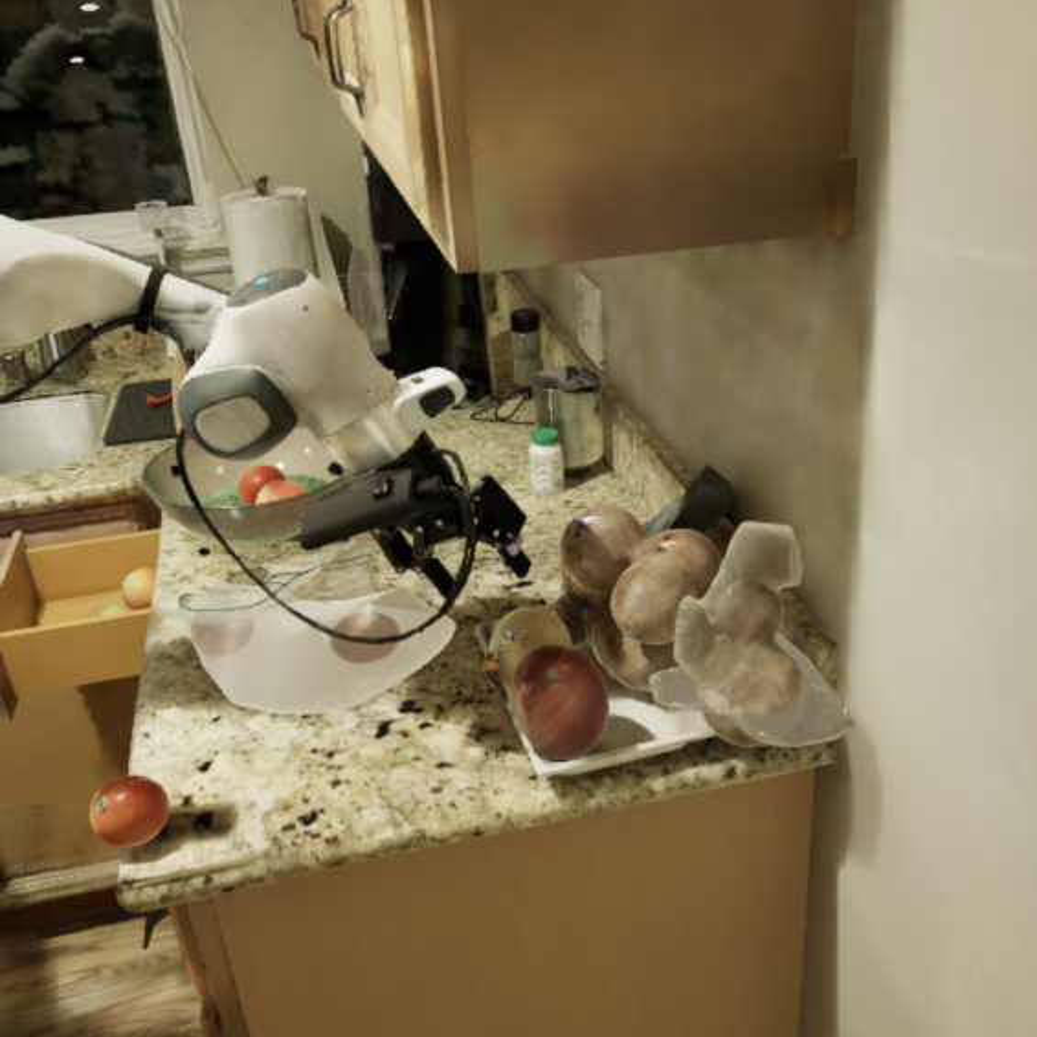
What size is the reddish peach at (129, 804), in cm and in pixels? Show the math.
True span ≈ 6.1 cm
Edge pixels: (129, 774), (129, 846)
Apparent span = 846 − 774 = 72 px
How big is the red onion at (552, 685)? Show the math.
True span ≈ 10.3 cm
Edge pixels: (534, 649), (585, 752)
Apparent span = √((585 − 534)² + (752 − 649)²) = 115 px
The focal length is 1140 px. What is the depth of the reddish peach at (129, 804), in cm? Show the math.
Depth = focal length × true span ÷ apparent span = 1140 × 6.1 ÷ 72 = 96.6 cm
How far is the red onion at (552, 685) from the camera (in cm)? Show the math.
Depth = focal length × true span ÷ apparent span = 1140 × 10.3 ÷ 115 = 102.1 cm
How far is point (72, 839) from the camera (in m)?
2.02
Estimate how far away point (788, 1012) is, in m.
1.32
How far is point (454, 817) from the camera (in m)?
1.02
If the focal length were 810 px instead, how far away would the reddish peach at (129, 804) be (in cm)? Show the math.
Depth = focal length × true span ÷ apparent span = 810 × 6.1 ÷ 72 = 68.6 cm
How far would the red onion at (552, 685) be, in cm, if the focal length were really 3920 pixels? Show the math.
Depth = focal length × true span ÷ apparent span = 3920 × 10.3 ÷ 115 = 351.1 cm
